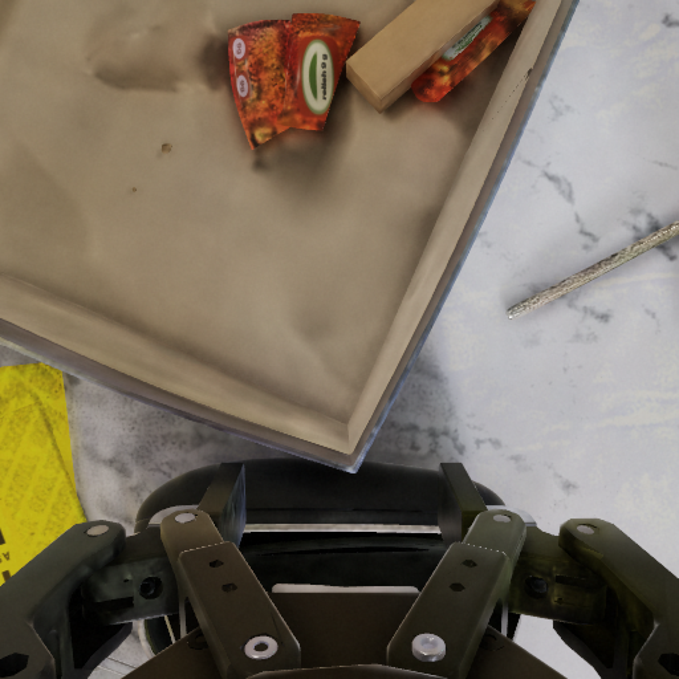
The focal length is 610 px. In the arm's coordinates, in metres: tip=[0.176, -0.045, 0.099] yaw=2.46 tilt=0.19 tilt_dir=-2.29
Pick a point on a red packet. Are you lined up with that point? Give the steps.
Red packet: pixel (259, 44)
Going straight down, the gripper lands at: (340, 437)
Error right in the image ≈ -0.038 m
Error up in the image ≈ 0.190 m
Image right, in the arm's axes = (cos(yaw), sin(yaw)) = (cos(2.46), sin(2.46)) = (-0.777, 0.630)
Image up, in the arm's axes = (-sin(yaw), cos(yaw)) = (-0.630, -0.777)
Move = error right * image right + error up * image up = -0.038 * (-0.777, 0.630) + 0.190 * (-0.630, -0.777) = (-0.090, -0.172) m
New position = tip + move = (0.176, -0.045) + (-0.090, -0.172) = (0.086, -0.217) m
Distance to move = sqrt((-0.090)^2 + (-0.172)^2) = 0.194 m
Lined up (within 0.02 m)? 0.194 >= 0.02, so no
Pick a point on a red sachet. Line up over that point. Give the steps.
Red sachet: pixel (446, 68)
Going straight down, the gripper lands at: (340, 437)
Error right in the image ≈ 0.052 m
Error up in the image ≈ 0.179 m
Image right, in the arm's axes = (cos(yaw), sin(yaw)) = (cos(2.46), sin(2.46)) = (-0.777, 0.630)
Image up, in the arm's axes = (-sin(yaw), cos(yaw)) = (-0.630, -0.777)
Move = error right * image right + error up * image up = 0.052 * (-0.777, 0.630) + 0.179 * (-0.630, -0.777) = (-0.153, -0.106) m
New position = tip + move = (0.176, -0.045) + (-0.153, -0.106) = (0.023, -0.151) m
Distance to move = sqrt((-0.153)^2 + (-0.106)^2) = 0.186 m
Lined up already (within 0.02 m)? 0.186 >= 0.02, so no
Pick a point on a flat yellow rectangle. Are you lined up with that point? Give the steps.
Flat yellow rectangle: pixel (47, 385)
Going straight down, the gripper lands at: (340, 437)
Error right in the image ≈ -0.144 m
Error up in the image ≈ 0.026 m
Image right, in the arm's axes = (cos(yaw), sin(yaw)) = (cos(2.46), sin(2.46)) = (-0.777, 0.630)
Image up, in the arm's axes = (-sin(yaw), cos(yaw)) = (-0.630, -0.777)
Move = error right * image right + error up * image up = -0.144 * (-0.777, 0.630) + 0.026 * (-0.630, -0.777) = (0.096, -0.111) m
New position = tip + move = (0.176, -0.045) + (0.096, -0.111) = (0.272, -0.156) m
Distance to move = sqrt(0.096^2 + (-0.111)^2) = 0.147 m
Lined up (within 0.02 m)? 0.147 >= 0.02, so no
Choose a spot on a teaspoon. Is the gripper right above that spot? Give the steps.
Teaspoon: pixel (626, 253)
Going straight down, the gripper lands at: (340, 437)
Error right in the image ≈ 0.139 m
Error up in the image ≈ 0.089 m
Image right, in the arm's axes = (cos(yaw), sin(yaw)) = (cos(2.46), sin(2.46)) = (-0.777, 0.630)
Image up, in the arm's axes = (-sin(yaw), cos(yaw)) = (-0.630, -0.777)
Move = error right * image right + error up * image up = 0.139 * (-0.777, 0.630) + 0.089 * (-0.630, -0.777) = (-0.164, 0.018) m
New position = tip + move = (0.176, -0.045) + (-0.164, 0.018) = (0.012, -0.027) m
Distance to move = sqrt((-0.164)^2 + 0.018^2) = 0.165 m
Lined up (within 0.02 m)? 0.165 >= 0.02, so no
